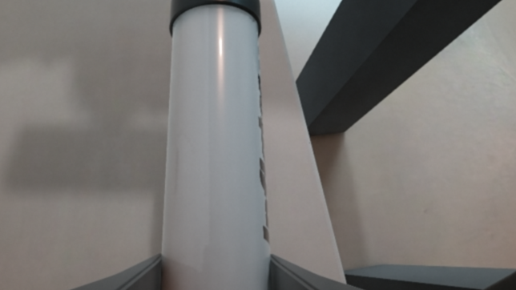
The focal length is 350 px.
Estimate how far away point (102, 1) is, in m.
0.23
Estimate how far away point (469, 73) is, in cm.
112.6
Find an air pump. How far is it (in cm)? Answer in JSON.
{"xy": [197, 229], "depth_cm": 10.0}
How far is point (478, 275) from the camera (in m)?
0.52
